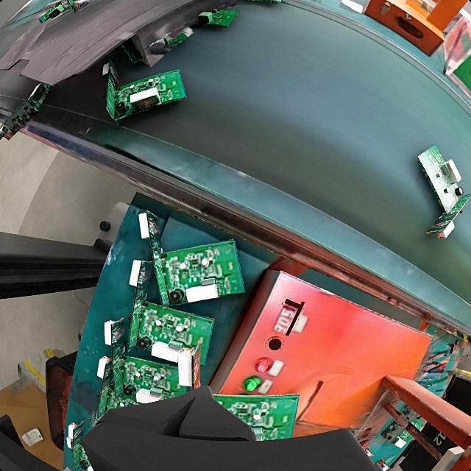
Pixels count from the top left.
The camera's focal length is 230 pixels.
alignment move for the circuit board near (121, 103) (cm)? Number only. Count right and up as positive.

-10.6, +24.4

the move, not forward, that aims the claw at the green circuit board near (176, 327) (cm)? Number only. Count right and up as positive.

-4.5, +0.9

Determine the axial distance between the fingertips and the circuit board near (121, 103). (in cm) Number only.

5.9

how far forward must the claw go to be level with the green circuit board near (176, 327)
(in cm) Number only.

11.3

